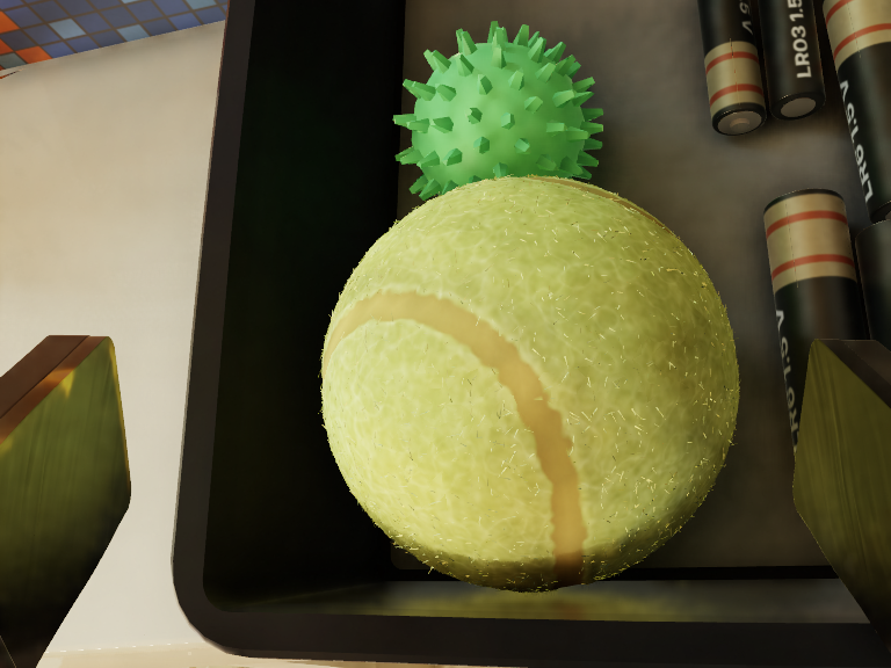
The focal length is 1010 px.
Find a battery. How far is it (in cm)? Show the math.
Location: (788, 28)
Opposite edges: (764, 61), (819, 55)
Apparent span = √((819 - 764)² + (61 - 55)²) = 55 px
Physical span ≈ 1.0 cm
Depth = focal length × physical span / apparent span = 1010 × 1.0 / 55 = 18.4 cm
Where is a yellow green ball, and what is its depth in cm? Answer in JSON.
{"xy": [545, 412], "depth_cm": 12.7}
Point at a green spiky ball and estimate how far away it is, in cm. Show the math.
Location: (491, 117)
Opposite edges: (393, 118), (593, 93)
Apparent span = √((593 - 393)² + (118 - 93)²) = 202 px
Physical span ≈ 3.7 cm
Depth = focal length × physical span / apparent span = 1010 × 3.7 / 202 = 18.5 cm
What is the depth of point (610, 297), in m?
0.131
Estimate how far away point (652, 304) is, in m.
0.133
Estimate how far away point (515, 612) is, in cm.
13.6
